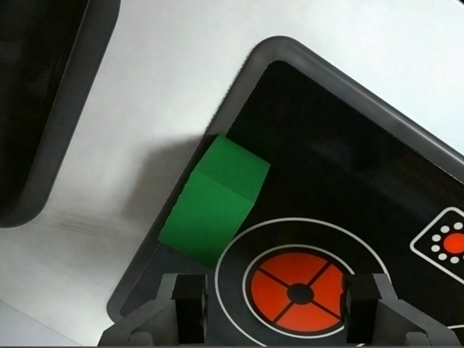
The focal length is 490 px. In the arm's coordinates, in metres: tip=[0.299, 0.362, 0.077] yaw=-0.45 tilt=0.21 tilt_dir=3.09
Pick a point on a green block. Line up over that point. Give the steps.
Green block: pixel (215, 186)
Where the gripper would land: (296, 203)
Offset right in the picture ≈ -0.027 m
Offset up in the picture ≈ 0.025 m
Picture right, in the arm's axes = (cos(yaw), sin(yaw)) = (cos(-0.45), sin(-0.45)) = (0.900, -0.435)
Picture up, in the arm's axes = (-sin(yaw), cos(yaw)) = (0.435, 0.900)
Move = offset right × picture right + offset up × picture up = -0.027 × (0.900, -0.435) + 0.025 × (0.435, 0.900) = (-0.013, 0.034) m
Goal = tip + move = (0.299, 0.362) + (-0.013, 0.034) = (0.286, 0.396) m
Length of the move = √((-0.013)² + 0.034²) = 0.036 m
Already lined up (within 0.02 m)? 0.036 ≥ 0.02, so no
